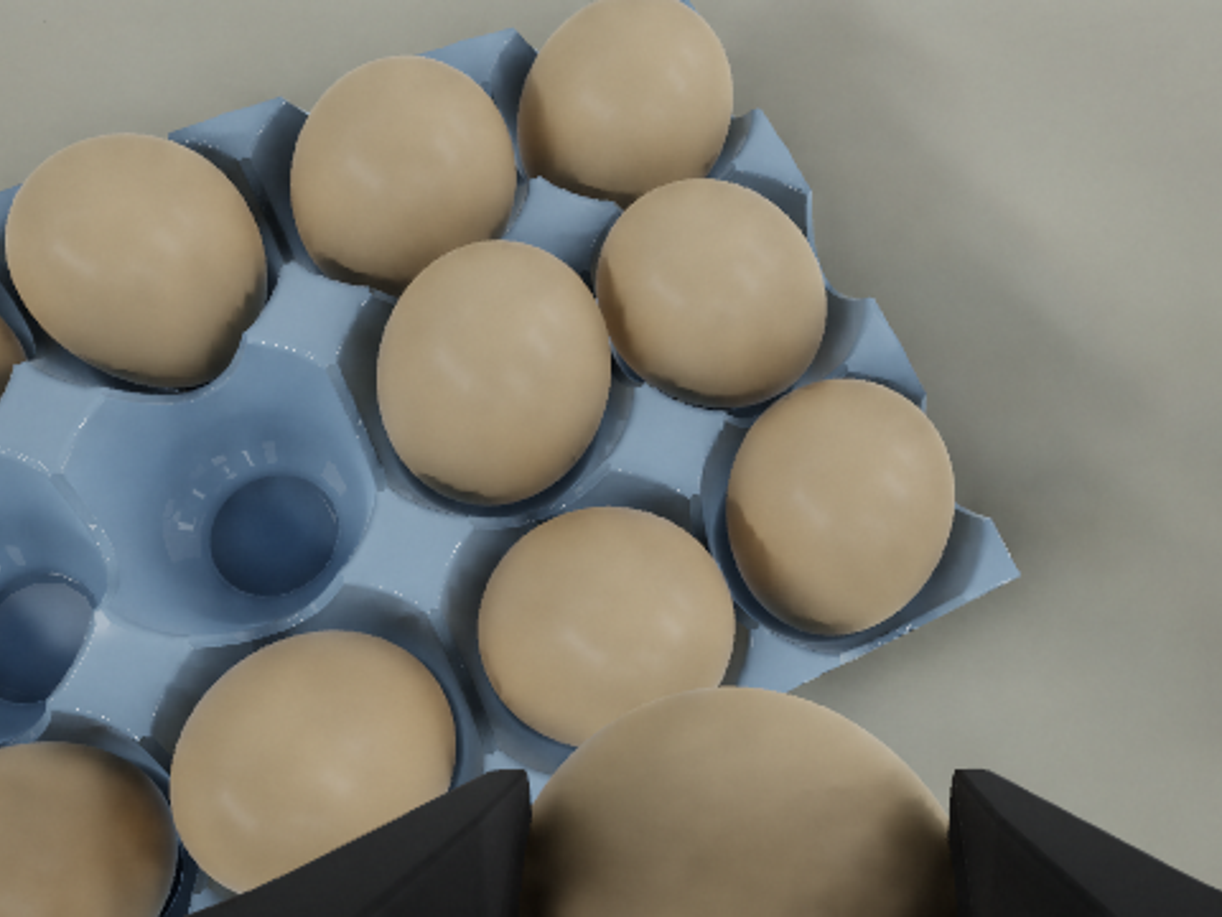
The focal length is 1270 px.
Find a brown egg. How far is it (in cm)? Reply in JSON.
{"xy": [166, 235], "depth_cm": 21.3}
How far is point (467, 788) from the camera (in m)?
0.086
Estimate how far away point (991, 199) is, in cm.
28.8
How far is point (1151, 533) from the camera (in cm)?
26.1
